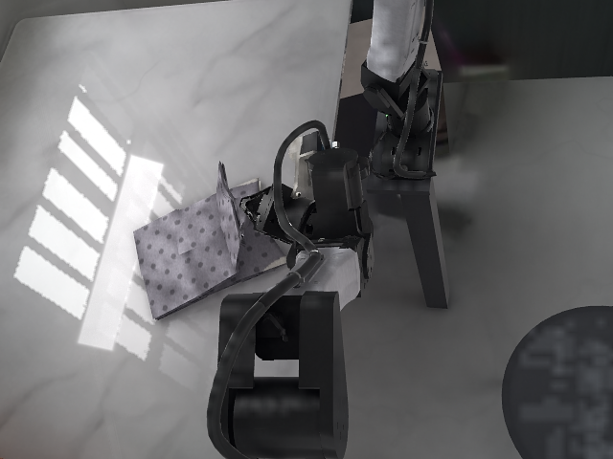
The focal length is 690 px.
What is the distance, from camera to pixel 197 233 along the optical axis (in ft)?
3.400

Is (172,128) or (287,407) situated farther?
(172,128)

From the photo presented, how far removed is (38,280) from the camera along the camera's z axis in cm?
110.8

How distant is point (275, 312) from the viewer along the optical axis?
551 mm

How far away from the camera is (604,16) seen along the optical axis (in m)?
1.689

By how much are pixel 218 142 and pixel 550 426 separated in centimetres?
70.6

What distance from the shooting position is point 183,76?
123.6 centimetres

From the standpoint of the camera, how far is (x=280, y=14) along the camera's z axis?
1.249 metres

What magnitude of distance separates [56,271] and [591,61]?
146.6cm

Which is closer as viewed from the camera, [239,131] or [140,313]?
[140,313]

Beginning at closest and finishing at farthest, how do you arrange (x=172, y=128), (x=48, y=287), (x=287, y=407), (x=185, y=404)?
(x=287, y=407)
(x=185, y=404)
(x=48, y=287)
(x=172, y=128)

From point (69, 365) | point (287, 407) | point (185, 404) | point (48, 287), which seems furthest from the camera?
point (48, 287)

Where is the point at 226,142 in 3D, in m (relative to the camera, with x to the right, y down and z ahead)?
(-0.133, -0.146, 1.146)

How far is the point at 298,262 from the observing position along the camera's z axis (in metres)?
0.673

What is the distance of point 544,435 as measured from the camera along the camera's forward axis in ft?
3.568

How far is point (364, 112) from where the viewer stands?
1685 mm

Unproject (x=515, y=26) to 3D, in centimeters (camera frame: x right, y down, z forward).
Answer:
(53.5, -52.0, 175.8)

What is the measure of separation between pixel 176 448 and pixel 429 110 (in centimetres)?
61.4

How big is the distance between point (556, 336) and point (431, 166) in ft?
1.243

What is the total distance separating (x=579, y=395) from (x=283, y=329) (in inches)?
29.95

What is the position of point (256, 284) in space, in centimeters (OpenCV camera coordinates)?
(-7.4, 8.1, 101.3)

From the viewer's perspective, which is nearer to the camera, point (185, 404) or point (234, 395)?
point (234, 395)

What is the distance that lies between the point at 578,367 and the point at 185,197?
2.290ft
